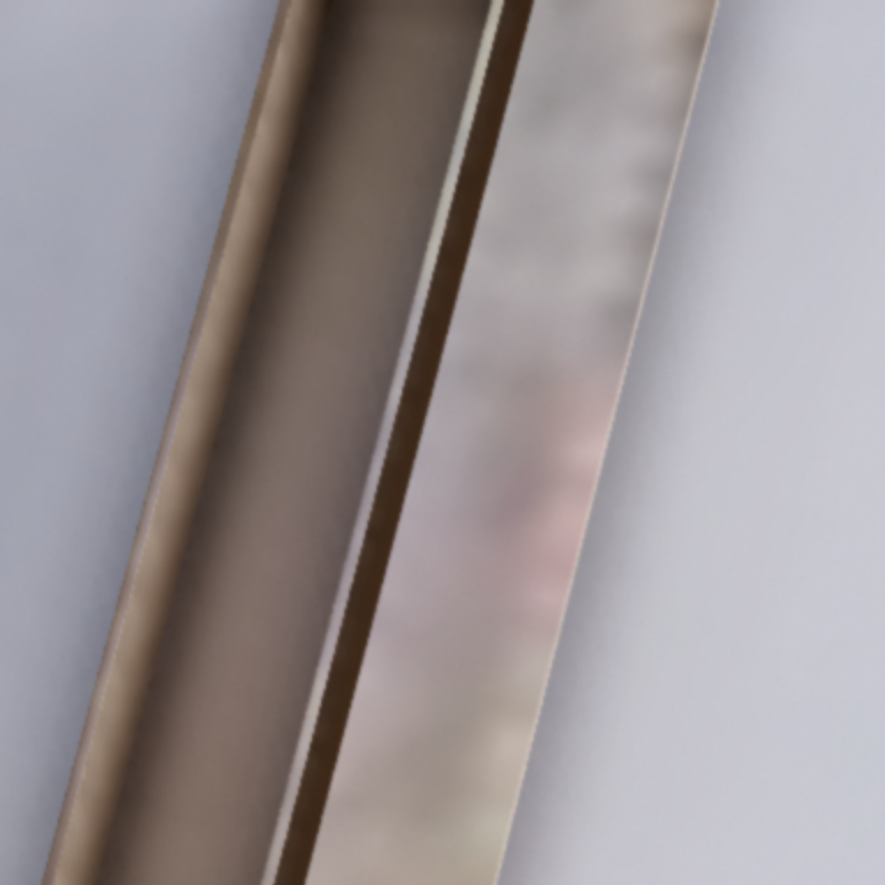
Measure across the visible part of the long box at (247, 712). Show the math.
True size ≈ 5.4 cm
Opposite edges: (97, 678), (523, 776)
Size in the image = √((523 - 97)² + (776 - 678)²) = 437 px
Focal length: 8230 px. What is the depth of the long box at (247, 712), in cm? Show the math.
Depth = focal length · true size / size in the image = 8230 · 5.4 / 437 = 101.7 cm
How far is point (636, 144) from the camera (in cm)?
100.7
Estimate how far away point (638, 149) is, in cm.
100.7
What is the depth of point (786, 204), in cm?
103.2
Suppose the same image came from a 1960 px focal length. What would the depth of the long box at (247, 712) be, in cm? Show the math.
Depth = focal length · true size / size in the image = 1960 · 5.4 / 437 = 24.2 cm
